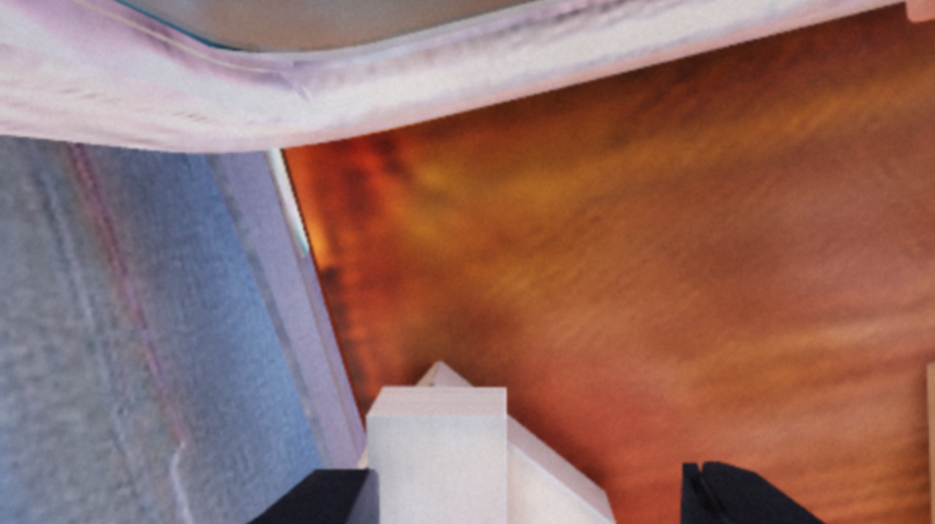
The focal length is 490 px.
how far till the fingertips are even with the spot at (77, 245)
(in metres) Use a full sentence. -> Along where the gripper points, the separation between its tips and the spot at (77, 245) is 0.132m.
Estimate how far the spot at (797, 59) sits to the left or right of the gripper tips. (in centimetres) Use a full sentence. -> The off-center distance of the spot at (797, 59) from the gripper centerline is 6.6cm right.
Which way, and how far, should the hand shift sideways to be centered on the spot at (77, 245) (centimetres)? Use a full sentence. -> Compared with the fingertips, the spot at (77, 245) sits off to the side by 19.0cm left.
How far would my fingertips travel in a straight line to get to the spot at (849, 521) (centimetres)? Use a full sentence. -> Right now, the spot at (849, 521) is 11.2cm from the gripper tips.
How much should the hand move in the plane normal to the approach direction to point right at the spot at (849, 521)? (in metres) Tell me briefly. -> It's 0.095m right and 0.039m down.
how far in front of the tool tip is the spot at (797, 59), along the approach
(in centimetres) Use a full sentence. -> In the gripper's forward direction, the gap from the tips to the spot at (797, 59) measures 4.5cm.
